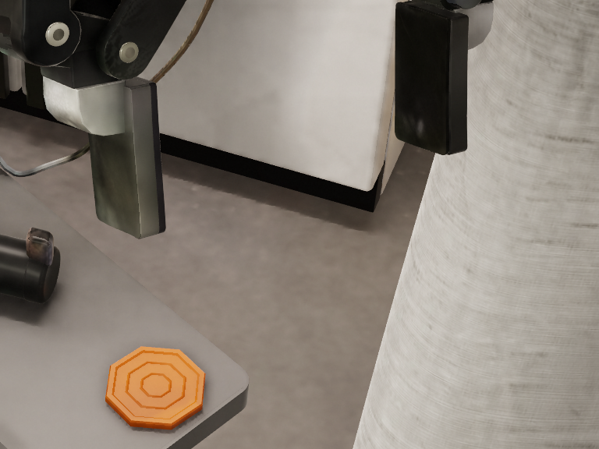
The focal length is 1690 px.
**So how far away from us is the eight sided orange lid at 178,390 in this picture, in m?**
1.10

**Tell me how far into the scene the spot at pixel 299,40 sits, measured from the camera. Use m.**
2.17

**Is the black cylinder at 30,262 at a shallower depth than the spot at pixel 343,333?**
Yes.

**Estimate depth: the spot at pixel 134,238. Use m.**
2.35

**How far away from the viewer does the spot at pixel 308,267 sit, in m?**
2.34

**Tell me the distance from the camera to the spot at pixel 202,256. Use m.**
2.34

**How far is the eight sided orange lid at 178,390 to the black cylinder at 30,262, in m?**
0.13

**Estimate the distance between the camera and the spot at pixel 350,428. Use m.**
2.15

